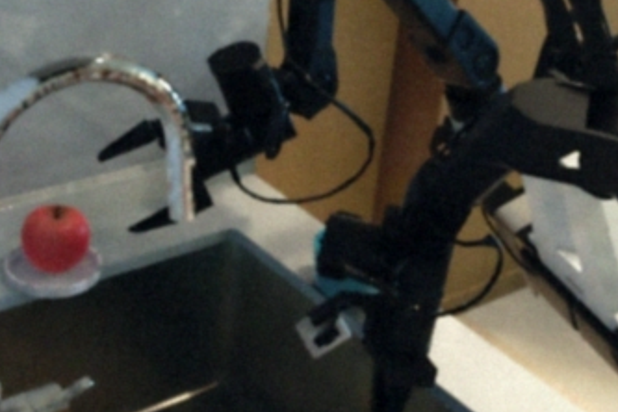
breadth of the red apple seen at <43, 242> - 0.07 m.
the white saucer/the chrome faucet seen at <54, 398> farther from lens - The white saucer.
